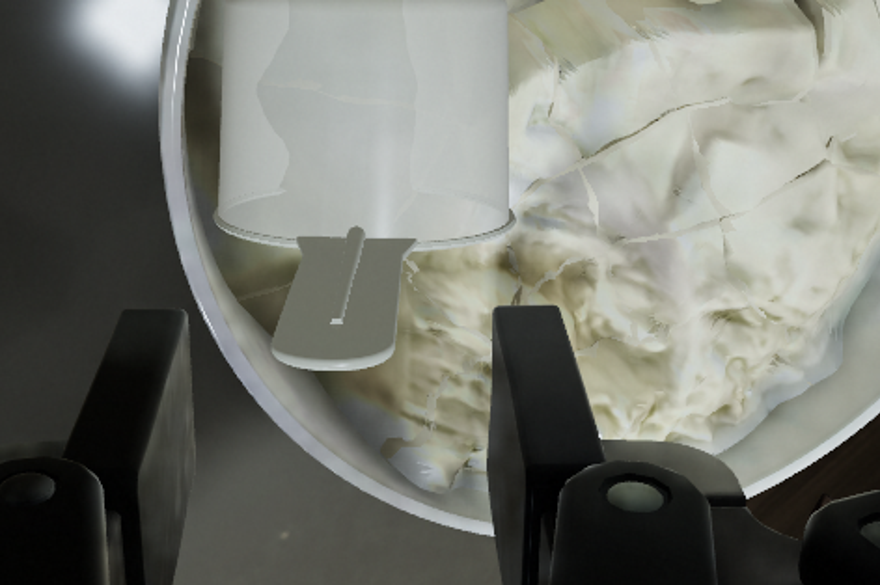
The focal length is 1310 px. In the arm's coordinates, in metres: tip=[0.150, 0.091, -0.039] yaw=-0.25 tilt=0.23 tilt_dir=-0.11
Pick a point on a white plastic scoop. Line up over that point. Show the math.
White plastic scoop: at (371, 159)
Going straight down, the gripper lands at: (266, 239)
Error right in the image: about 0.014 m
Error up in the image: about 0.012 m
Image right, in the arm's axes = (cos(yaw), sin(yaw)) = (cos(-0.25), sin(-0.25)) = (0.969, -0.247)
Image up, in the arm's axes = (-sin(yaw), cos(yaw)) = (0.247, 0.969)
Move = error right * image right + error up * image up = 0.014 * (0.969, -0.247) + 0.012 * (0.247, 0.969) = (0.017, 0.008) m
Target = tip + move = (0.150, 0.091) + (0.017, 0.008) = (0.167, 0.099) m
Length of the move = sqrt(0.017^2 + 0.008^2) = 0.019 m
Lined up before moving (within 0.02 m)? 0.019 < 0.02, so yes
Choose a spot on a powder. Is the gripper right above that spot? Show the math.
Powder: at (552, 217)
Going straight down, the gripper lands at: (266, 239)
Error right in the image: about 0.061 m
Error up in the image: about -0.014 m
Image right, in the arm's axes = (cos(yaw), sin(yaw)) = (cos(-0.25), sin(-0.25)) = (0.969, -0.247)
Image up, in the arm's axes = (-sin(yaw), cos(yaw)) = (0.247, 0.969)
Move = error right * image right + error up * image up = 0.061 * (0.969, -0.247) + (-0.014) * (0.247, 0.969) = (0.056, -0.029) m
Target = tip + move = (0.150, 0.091) + (0.056, -0.029) = (0.206, 0.062) m
Length of the move = sqrt(0.056^2 + (-0.029)^2) = 0.063 m
Lined up (within 0.02 m)? 0.063 >= 0.02, so no
